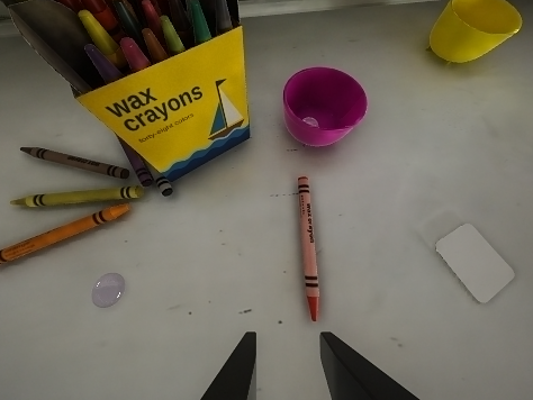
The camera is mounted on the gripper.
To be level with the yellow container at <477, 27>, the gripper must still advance 104mm.
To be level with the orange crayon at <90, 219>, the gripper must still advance 55mm.
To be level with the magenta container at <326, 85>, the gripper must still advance 73mm.
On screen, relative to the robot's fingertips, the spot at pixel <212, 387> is lower.
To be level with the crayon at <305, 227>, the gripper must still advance 54mm.
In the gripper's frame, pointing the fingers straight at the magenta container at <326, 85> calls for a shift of 45mm right and 148mm up.
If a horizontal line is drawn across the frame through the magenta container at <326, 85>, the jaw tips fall below it.
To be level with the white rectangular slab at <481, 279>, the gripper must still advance 49mm.
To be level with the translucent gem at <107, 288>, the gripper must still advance 41mm.
